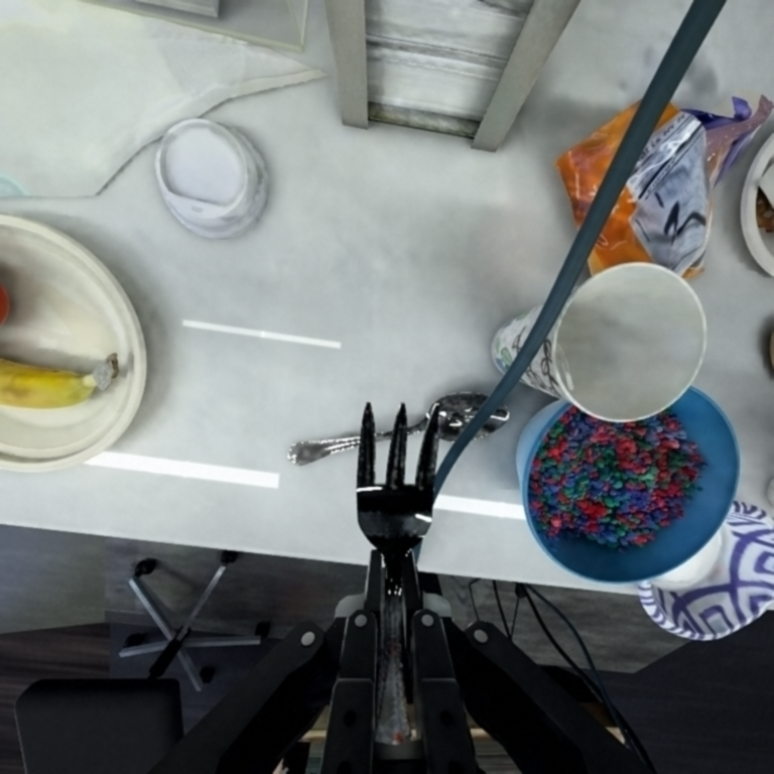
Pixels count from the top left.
In which lateral direction, left or right, does the white plastic lid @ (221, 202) sit relative to the gripper? Reply in plain English. -> Going by the photo, left.
In which lateral direction, left or right, does the blue bowl @ (703, 517) sit relative to the gripper? Reply in plain English. -> Going by the photo, right.
Camera-to-white plastic lid range? Reply in plain English. -> Its depth is about 8.7 in.
Tool tip moves 1.7 in along its heading. Still short of the blue bowl @ (703, 517) afterwards? Return a boolean. -> True
In the gripper's frame, what's the up/down move from the current aim to the white plastic lid? Reply in plain English. -> Offset is 9.9 in up.
